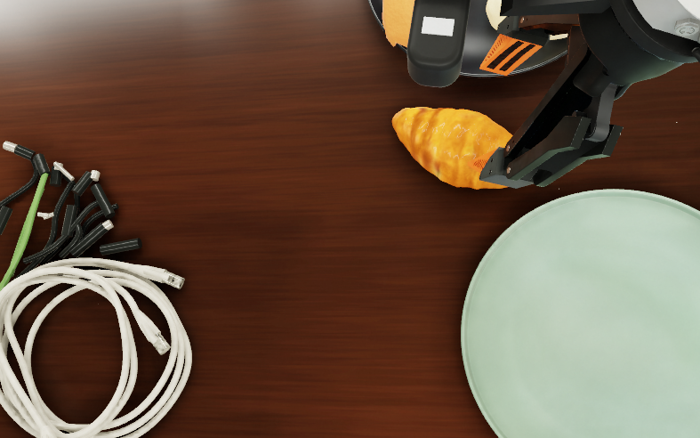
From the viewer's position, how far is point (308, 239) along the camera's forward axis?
0.691m

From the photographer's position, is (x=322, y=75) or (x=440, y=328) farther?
(x=322, y=75)

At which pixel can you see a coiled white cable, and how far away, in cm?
(42, 420), 65.9 cm

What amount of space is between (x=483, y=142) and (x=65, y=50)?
488 mm

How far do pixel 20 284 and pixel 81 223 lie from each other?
8.8 cm

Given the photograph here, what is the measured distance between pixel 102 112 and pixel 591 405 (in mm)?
572

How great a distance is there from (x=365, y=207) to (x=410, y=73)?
0.286 metres

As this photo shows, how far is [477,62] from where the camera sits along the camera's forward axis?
0.693 meters

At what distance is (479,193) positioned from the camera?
0.671 meters

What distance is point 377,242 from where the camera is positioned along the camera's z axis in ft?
2.224

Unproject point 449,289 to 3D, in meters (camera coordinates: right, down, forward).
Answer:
(0.092, 0.065, 0.655)

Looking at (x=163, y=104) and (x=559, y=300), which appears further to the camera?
(x=163, y=104)

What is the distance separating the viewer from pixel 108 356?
699 mm

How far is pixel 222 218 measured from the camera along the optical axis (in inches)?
28.07

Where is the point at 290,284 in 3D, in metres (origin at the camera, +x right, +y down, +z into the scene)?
(-0.058, 0.063, 0.683)

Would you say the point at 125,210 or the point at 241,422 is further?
the point at 125,210

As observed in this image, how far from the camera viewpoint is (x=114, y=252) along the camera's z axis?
0.717 meters

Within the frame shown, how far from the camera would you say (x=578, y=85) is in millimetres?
457
